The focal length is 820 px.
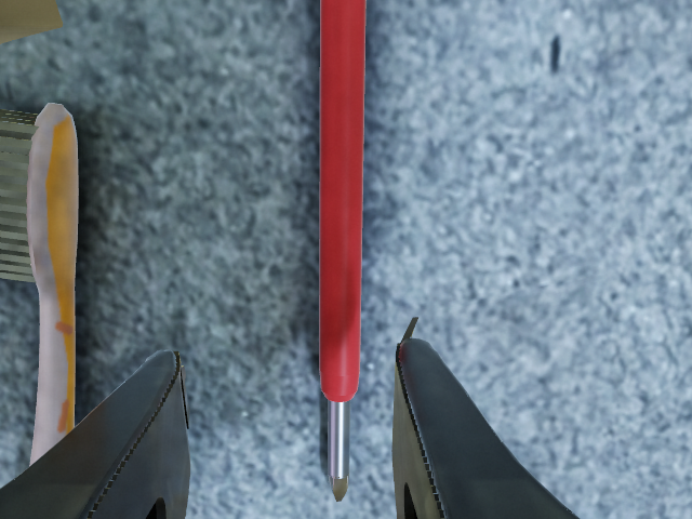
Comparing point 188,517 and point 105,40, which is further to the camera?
point 188,517

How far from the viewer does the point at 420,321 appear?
133mm

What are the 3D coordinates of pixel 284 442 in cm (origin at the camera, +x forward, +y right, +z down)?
(13.8, -1.0, 3.1)

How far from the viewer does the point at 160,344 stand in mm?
134

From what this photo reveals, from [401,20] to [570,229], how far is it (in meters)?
0.042

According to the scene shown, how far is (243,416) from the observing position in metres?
0.137

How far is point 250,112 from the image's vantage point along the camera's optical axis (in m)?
0.124

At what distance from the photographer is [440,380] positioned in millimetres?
91

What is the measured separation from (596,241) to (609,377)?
24 millimetres

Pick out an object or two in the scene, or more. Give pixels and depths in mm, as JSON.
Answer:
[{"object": "thin red screwdriver", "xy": [341, 233], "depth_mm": 123}]

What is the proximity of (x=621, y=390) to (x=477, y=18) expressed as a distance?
0.065 m

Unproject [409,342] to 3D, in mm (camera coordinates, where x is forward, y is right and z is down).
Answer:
(103, 8, 10)

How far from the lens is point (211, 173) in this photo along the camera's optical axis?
12.7 centimetres

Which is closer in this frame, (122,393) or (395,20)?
(122,393)

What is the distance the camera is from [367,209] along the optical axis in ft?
0.420

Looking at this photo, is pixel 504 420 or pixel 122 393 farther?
pixel 504 420

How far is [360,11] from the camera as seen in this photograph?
11.6cm
